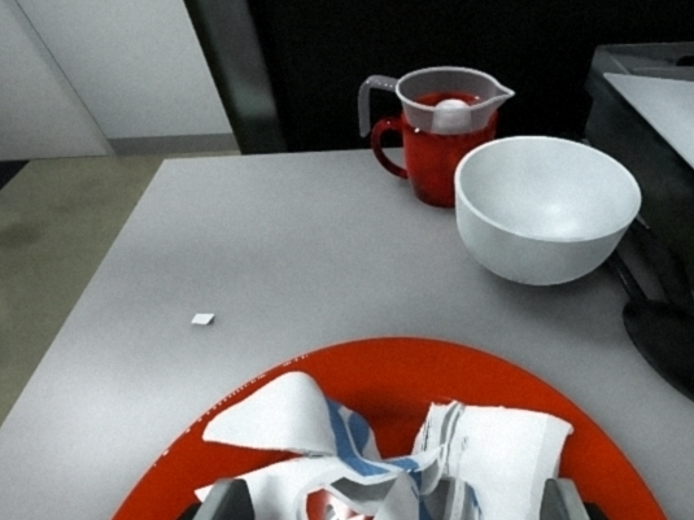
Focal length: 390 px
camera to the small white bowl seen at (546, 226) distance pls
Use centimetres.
31.9 cm

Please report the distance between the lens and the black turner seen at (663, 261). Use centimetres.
25.7 cm

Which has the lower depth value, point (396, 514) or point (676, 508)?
point (396, 514)

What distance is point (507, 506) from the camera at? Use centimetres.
12.4 cm

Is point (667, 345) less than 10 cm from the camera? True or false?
false

